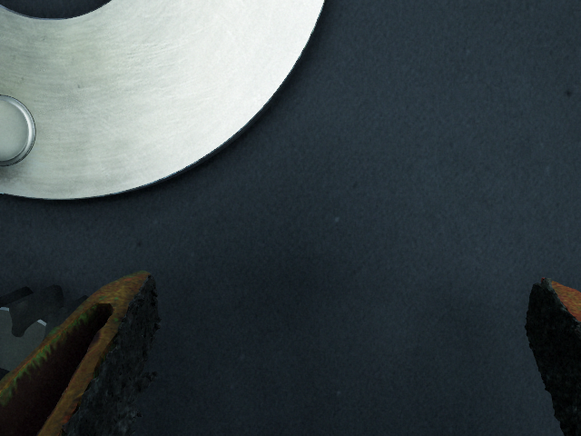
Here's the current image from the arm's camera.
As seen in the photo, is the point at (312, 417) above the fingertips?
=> No.
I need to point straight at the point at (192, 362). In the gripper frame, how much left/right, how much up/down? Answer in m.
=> Shift 0.036 meters left and 0.040 meters down.
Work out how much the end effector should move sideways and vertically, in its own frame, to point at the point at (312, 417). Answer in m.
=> Move 0.004 meters left and 0.052 meters down.
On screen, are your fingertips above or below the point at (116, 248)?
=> The fingertips appear below the point at (116, 248) in the frame.
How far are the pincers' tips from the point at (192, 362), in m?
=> Something like 0.061 meters.
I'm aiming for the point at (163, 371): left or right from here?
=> That's left.
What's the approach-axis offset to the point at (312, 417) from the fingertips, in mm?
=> 24 millimeters.
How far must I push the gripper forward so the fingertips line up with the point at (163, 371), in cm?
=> About 2.8 centimeters, forward only.
